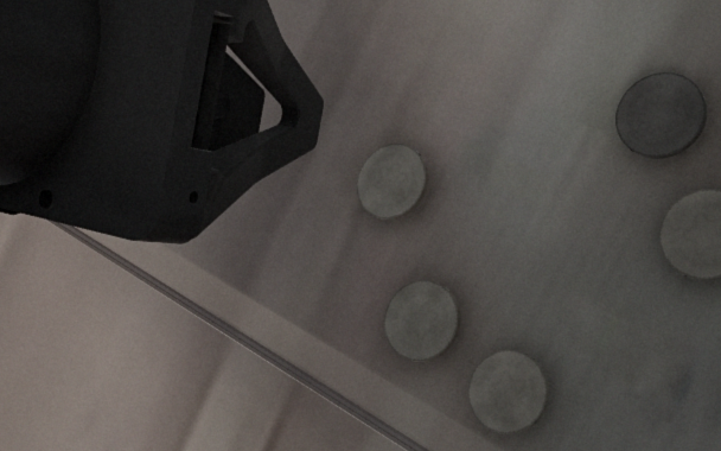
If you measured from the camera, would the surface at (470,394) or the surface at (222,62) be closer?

I'd say the surface at (222,62).

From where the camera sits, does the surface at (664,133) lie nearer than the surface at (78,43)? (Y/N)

N

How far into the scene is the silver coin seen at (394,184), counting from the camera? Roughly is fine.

Depth: 37 centimetres.

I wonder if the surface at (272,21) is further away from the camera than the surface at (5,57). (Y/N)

Y

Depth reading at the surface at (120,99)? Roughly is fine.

Roughly 22 centimetres.

